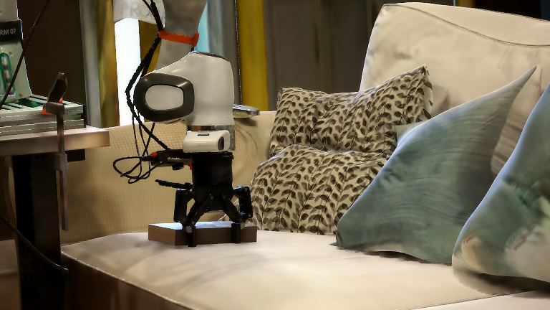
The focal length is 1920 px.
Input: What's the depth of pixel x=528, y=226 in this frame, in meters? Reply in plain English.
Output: In this image, the depth of pixel x=528, y=226 is roughly 2.95 m.
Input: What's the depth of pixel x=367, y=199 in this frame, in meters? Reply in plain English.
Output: In this image, the depth of pixel x=367, y=199 is roughly 3.40 m.
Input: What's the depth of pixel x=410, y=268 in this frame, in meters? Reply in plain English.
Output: In this image, the depth of pixel x=410, y=268 is roughly 3.21 m.
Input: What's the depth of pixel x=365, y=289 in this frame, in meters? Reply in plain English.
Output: In this image, the depth of pixel x=365, y=289 is roughly 3.03 m.
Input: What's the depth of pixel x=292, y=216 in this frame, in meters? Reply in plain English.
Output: In this image, the depth of pixel x=292, y=216 is roughly 3.63 m.
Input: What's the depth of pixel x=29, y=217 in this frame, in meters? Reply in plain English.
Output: In this image, the depth of pixel x=29, y=217 is roughly 3.49 m.
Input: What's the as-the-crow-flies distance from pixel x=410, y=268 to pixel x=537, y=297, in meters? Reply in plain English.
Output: From pixel x=410, y=268 to pixel x=537, y=297 it is 0.31 m.
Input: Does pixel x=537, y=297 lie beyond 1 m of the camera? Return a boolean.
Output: true
